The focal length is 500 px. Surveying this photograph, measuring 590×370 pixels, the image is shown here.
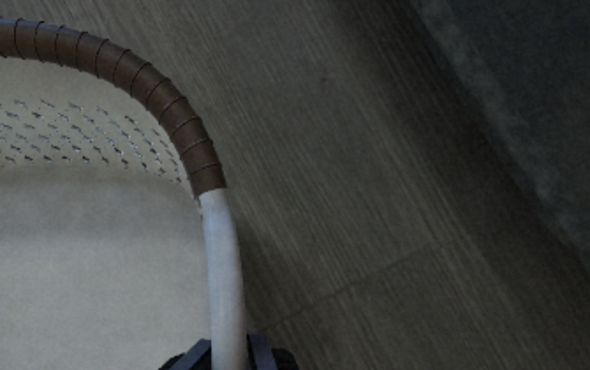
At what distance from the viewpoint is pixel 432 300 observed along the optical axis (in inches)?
11.79

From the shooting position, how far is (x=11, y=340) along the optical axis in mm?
280

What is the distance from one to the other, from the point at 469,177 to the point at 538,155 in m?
0.125

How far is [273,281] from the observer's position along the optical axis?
297 millimetres

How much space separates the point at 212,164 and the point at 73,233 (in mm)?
185

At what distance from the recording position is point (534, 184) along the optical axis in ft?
0.635

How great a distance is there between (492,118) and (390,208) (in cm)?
11.7

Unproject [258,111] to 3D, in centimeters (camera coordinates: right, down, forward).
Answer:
(-2.5, -4.3, 31.0)

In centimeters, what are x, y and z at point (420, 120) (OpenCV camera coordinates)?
(6.9, -3.6, 31.3)

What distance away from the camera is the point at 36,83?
0.182 meters

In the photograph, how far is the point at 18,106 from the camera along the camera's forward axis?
0.685 feet

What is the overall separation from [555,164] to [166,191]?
200 millimetres

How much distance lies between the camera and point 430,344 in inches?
11.66

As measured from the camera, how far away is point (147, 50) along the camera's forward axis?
0.313 metres

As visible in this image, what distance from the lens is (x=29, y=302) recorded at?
0.283 metres

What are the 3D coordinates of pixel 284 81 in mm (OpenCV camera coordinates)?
(-9, -61, 313)
